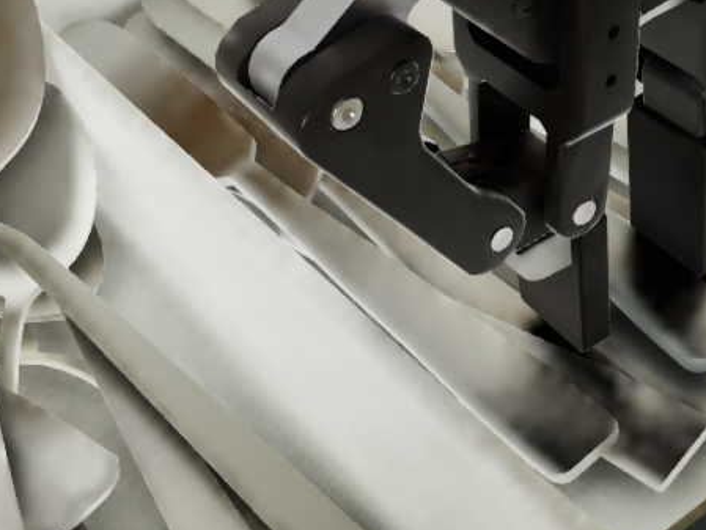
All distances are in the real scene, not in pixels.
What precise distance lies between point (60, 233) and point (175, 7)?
0.115 meters

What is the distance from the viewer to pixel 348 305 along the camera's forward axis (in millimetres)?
211

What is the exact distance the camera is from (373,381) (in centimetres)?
20.7

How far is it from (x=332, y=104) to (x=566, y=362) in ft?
0.335

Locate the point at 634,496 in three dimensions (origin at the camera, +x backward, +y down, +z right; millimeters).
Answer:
(-231, 45, 55)

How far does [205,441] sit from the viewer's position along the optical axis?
0.224 m

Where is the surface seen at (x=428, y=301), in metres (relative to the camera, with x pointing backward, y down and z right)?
(-0.258, 0.008, 0.016)

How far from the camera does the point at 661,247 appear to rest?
0.259 metres

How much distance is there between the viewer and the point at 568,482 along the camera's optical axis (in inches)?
8.97

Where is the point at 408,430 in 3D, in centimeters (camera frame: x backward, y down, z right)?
(-20.4, 2.9, 1.0)

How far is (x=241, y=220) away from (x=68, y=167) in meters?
0.076

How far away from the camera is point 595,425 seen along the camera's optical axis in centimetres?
23.0

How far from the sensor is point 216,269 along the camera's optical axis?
0.252 meters

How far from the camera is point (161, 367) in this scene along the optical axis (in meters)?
0.237

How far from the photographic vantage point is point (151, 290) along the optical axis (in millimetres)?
289
